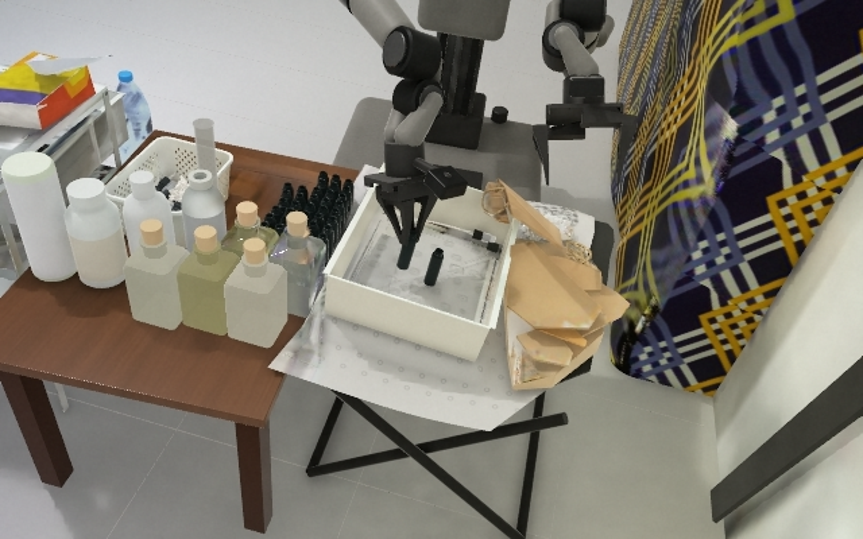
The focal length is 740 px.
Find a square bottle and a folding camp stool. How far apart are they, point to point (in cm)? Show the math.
Square bottle: pixel (161, 295), depth ≈ 95.8 cm
Folding camp stool: pixel (322, 352), depth ≈ 99.9 cm
Difference across the image ≈ 21.8 cm
Depth difference = 99.9 − 95.8 = 4.1 cm
Total distance = √(difference across the image² + depth difference²) = √(21.8² + 4.1²) = 22.2 cm
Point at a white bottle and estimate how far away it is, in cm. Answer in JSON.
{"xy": [92, 255], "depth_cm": 100.0}
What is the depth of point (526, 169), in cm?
167.4
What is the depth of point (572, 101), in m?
0.99
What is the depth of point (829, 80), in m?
1.03
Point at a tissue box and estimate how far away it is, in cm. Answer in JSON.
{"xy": [53, 82], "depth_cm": 105.9}
